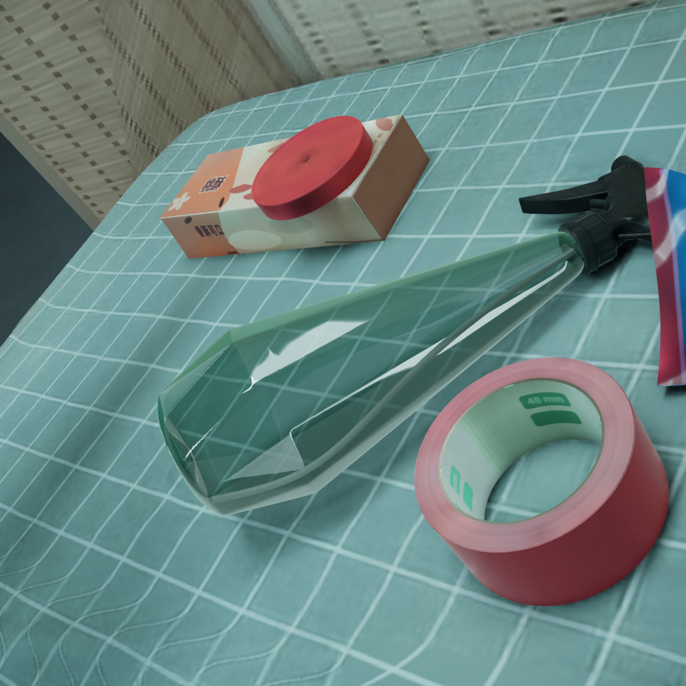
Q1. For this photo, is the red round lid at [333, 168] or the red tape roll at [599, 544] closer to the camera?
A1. the red tape roll

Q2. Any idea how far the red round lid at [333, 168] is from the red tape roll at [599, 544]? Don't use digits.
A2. three hundred fifty millimetres

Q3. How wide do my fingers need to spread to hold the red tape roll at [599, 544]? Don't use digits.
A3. ninety-five millimetres

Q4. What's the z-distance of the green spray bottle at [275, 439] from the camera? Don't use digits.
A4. four hundred thirty-six millimetres

